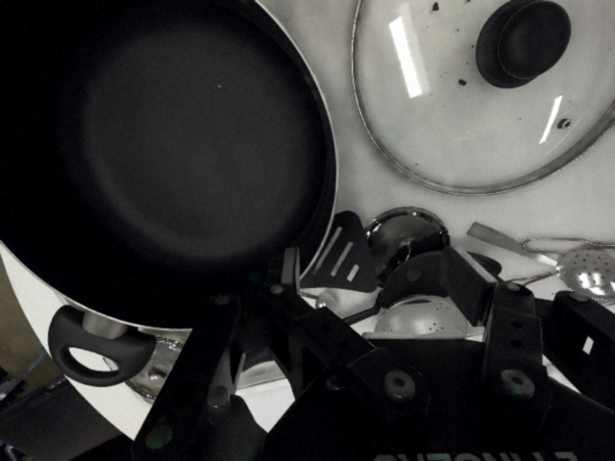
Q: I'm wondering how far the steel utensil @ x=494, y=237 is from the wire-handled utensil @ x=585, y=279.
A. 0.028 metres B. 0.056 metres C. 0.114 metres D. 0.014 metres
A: C
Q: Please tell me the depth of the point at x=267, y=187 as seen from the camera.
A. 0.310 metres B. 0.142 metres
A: A
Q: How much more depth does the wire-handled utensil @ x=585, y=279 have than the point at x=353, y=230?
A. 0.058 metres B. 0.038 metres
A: A
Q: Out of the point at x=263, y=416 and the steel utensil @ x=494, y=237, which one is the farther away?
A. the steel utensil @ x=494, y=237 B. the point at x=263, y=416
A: B
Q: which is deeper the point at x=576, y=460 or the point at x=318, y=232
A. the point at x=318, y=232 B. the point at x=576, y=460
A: A
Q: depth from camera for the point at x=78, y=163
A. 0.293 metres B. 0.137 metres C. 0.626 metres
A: A
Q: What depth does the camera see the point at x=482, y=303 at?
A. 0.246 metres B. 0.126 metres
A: B
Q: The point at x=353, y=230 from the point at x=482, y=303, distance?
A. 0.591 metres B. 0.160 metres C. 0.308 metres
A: B
